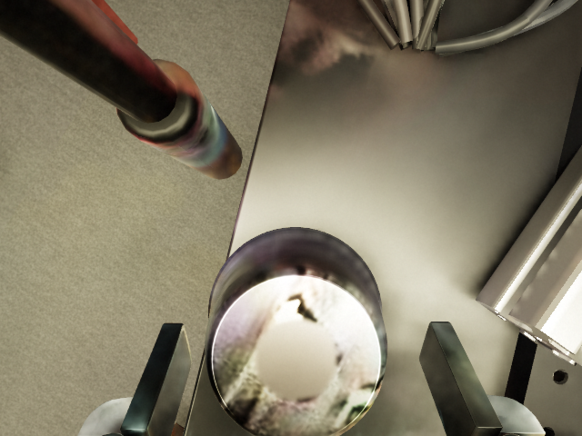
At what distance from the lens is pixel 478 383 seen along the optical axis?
10.1 centimetres

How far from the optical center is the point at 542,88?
0.529 ft

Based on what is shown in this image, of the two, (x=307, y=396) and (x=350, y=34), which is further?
(x=350, y=34)

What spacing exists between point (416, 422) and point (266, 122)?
0.156 m

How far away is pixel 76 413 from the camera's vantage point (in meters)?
1.063

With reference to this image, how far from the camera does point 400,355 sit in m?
0.162

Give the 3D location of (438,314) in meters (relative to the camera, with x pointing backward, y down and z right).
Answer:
(-0.162, 0.045, 0.069)

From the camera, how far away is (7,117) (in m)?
1.073

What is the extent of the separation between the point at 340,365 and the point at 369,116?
4.30 inches

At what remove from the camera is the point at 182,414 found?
1063mm

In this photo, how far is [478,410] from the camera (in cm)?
9.4

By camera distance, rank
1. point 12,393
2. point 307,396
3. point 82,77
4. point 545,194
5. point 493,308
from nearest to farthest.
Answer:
point 82,77, point 307,396, point 493,308, point 545,194, point 12,393

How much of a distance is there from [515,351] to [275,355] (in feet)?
0.400

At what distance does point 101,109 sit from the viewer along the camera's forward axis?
1074mm

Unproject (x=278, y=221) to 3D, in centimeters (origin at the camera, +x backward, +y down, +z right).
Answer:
(-16.2, 0.1, -0.6)

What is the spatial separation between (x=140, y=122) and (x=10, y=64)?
1334 mm

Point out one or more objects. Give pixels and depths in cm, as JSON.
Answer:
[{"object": "metallic cup", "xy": [274, 309], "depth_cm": 10.9}]

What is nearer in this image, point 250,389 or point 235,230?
point 250,389
